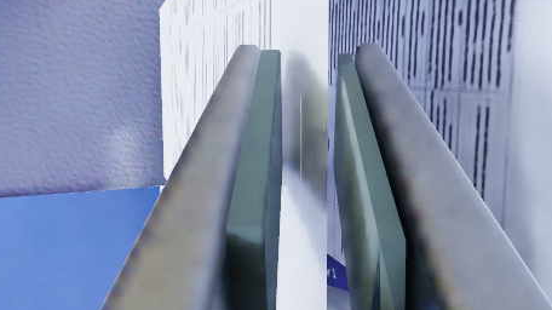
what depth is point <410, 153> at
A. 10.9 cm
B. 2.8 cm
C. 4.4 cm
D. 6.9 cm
C. 4.4 cm
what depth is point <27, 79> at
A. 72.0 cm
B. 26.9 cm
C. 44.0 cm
B. 26.9 cm
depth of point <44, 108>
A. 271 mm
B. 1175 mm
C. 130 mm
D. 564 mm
A. 271 mm
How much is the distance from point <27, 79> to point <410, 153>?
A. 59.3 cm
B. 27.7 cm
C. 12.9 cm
B. 27.7 cm
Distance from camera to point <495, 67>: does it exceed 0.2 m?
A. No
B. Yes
A. No
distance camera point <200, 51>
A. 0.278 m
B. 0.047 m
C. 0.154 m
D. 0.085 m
C. 0.154 m
